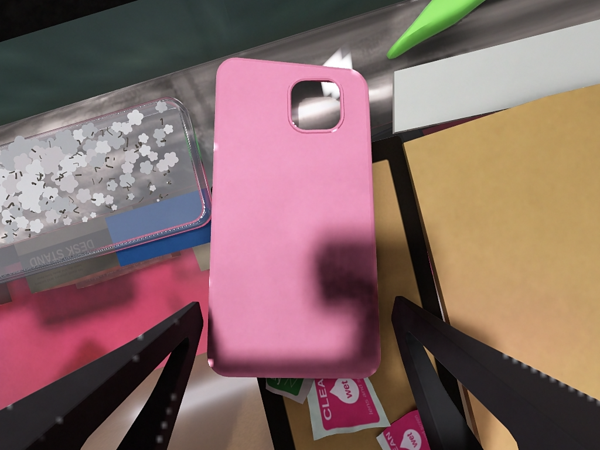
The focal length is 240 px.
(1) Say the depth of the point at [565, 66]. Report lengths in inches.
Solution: 5.3 inches
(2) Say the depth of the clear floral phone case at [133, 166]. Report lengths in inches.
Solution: 4.8 inches
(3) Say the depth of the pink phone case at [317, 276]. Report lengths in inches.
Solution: 4.5 inches
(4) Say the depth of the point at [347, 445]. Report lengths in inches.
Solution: 5.0 inches
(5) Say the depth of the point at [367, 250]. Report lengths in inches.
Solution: 4.6 inches
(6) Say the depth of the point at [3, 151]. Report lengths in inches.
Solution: 4.7 inches
